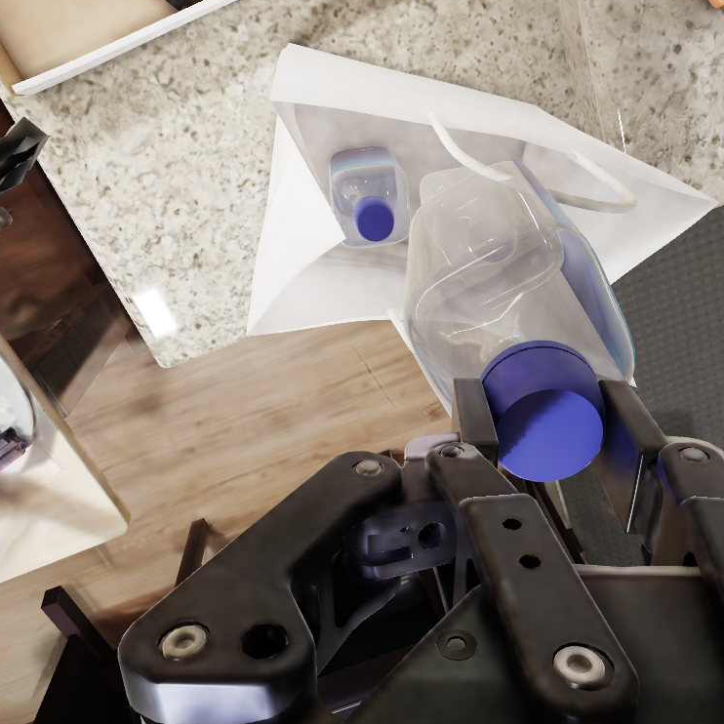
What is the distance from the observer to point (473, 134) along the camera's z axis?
642mm

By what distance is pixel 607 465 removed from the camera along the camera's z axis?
15.2 centimetres

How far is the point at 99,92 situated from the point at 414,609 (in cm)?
107.9

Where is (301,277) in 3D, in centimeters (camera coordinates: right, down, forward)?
(-4.0, -5.7, 47.1)

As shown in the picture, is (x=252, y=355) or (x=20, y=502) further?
(x=252, y=355)

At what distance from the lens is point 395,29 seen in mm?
608

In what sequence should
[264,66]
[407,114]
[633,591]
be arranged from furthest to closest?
[264,66] → [407,114] → [633,591]

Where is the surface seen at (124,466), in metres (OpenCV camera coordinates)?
(-0.598, 0.268, 1.738)

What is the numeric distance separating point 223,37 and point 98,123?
0.134m

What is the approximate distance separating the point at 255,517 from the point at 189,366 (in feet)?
1.527

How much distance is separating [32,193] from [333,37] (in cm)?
108.3

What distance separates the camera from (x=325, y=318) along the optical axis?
367mm

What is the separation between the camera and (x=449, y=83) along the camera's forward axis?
624mm

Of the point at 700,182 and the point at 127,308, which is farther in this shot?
the point at 127,308

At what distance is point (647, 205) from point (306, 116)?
34.5cm

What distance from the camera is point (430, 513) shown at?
4.73 inches

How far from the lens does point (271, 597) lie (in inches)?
3.46

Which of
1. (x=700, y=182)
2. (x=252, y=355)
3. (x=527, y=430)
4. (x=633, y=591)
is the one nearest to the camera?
(x=633, y=591)

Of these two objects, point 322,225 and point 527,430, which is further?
point 322,225

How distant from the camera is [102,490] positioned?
0.863 metres

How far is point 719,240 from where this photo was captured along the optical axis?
62.78 inches

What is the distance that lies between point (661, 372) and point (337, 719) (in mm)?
1829

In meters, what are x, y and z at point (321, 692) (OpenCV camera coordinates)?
(-0.073, 0.597, 1.184)
